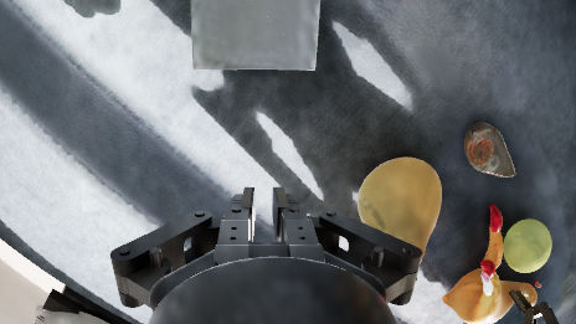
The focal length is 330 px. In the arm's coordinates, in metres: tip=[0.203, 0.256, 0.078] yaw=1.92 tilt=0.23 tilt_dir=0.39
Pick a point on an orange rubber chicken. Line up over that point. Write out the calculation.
Orange rubber chicken: at (473, 304)
Going straight down, the gripper lands at: (261, 155)
Error right in the picture ≈ 0.250 m
Error up in the picture ≈ -0.175 m
Picture right, in the arm's axes = (cos(yaw), sin(yaw)) = (cos(1.92), sin(1.92)) = (-0.342, 0.940)
Picture up, in the arm's axes = (-sin(yaw), cos(yaw)) = (-0.940, -0.342)
Move = error right × picture right + error up × picture up = 0.250 × (-0.342, 0.940) + (-0.175) × (-0.940, -0.342) = (0.079, 0.295) m
Target = tip + move = (0.203, 0.256) + (0.079, 0.295) = (0.282, 0.551) m
Length of the move = √(0.079² + 0.295²) = 0.305 m
Lined up already (within 0.02 m)? 0.305 ≥ 0.02, so no
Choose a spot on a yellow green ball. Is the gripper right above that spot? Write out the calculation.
Yellow green ball: at (535, 248)
Going straight down, the gripper lands at: (261, 155)
Error right in the picture ≈ 0.306 m
Error up in the picture ≈ -0.094 m
Picture right, in the arm's axes = (cos(yaw), sin(yaw)) = (cos(1.92), sin(1.92)) = (-0.342, 0.940)
Picture up, in the arm's axes = (-sin(yaw), cos(yaw)) = (-0.940, -0.342)
Move = error right × picture right + error up × picture up = 0.306 × (-0.342, 0.940) + (-0.094) × (-0.940, -0.342) = (-0.016, 0.320) m
Target = tip + move = (0.203, 0.256) + (-0.016, 0.320) = (0.187, 0.576) m
Length of the move = √((-0.016)² + 0.320²) = 0.320 m
Lined up (within 0.02 m)? 0.320 ≥ 0.02, so no
